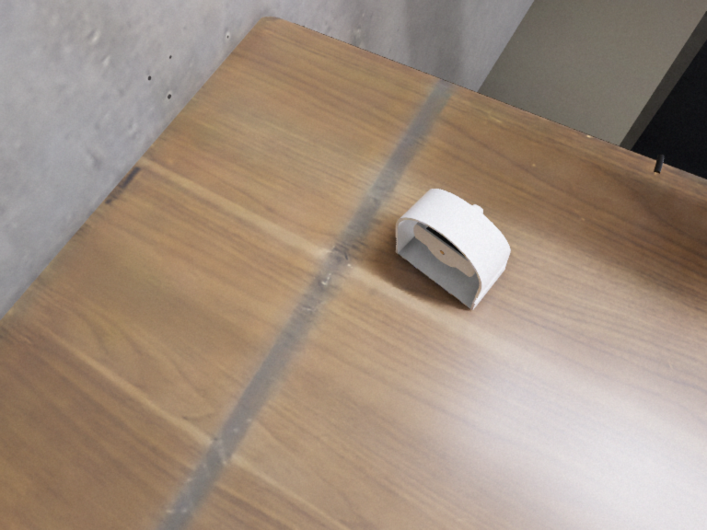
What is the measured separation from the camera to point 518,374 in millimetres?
390

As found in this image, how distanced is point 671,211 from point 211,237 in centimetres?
39.5

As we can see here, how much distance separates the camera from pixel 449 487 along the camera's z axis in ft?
1.189

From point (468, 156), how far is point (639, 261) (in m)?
0.168

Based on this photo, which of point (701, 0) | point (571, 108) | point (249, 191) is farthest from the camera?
point (701, 0)

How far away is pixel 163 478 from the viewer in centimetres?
37.9

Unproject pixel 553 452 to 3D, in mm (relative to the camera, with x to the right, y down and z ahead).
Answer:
(142, 133, 366)

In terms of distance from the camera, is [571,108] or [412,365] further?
[571,108]

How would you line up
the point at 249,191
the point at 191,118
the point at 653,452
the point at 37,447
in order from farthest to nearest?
the point at 191,118, the point at 249,191, the point at 37,447, the point at 653,452

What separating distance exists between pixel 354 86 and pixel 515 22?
4.482 ft

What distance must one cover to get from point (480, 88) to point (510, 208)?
127.4 centimetres

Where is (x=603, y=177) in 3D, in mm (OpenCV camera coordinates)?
(219, -77, 452)

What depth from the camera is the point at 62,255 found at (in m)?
0.461

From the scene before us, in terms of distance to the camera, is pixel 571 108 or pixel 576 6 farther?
pixel 576 6

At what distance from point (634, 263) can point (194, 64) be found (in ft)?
1.442

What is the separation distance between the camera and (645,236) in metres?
0.427

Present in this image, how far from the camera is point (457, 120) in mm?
488

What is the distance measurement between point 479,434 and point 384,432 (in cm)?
6.9

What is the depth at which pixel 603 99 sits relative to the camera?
5.058ft

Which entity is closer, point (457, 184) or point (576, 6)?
point (457, 184)

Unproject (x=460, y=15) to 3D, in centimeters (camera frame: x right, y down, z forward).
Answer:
(23.6, -55.1, 113.7)

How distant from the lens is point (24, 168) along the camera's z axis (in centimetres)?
39.9

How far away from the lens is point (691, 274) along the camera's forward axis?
0.411m
